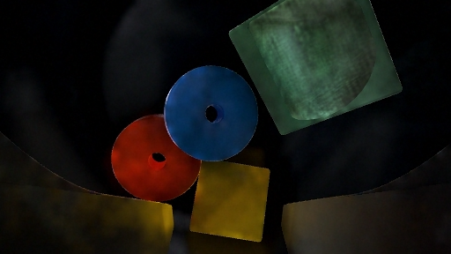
Query: Any idea how wide the blue round toy block @ 234,100 is in centimeters? Return JSON.
Result: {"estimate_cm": 3.6}
Query: How wide is the yellow cube block @ 220,197, for grasping purposes in centimeters? Return JSON.
Result: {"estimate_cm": 2.8}
Query: Estimate the camera's range to the yellow cube block @ 220,197. (Unit: centimeters) Return JSON.
Result: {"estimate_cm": 10.5}
Query: Please compare the blue round toy block @ 234,100 and the green toy block @ 300,70 and say which is nearer to the camera. Return JSON.
Result: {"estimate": "green toy block"}
